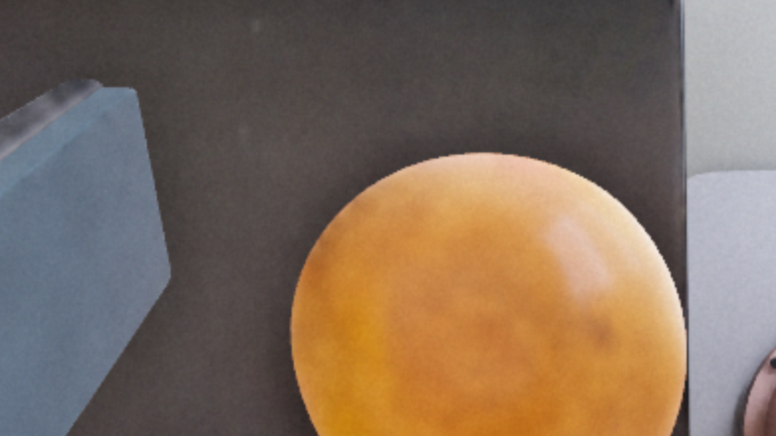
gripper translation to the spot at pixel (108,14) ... Left 0.06 meters; up 0.01 meters; forward 0.05 meters
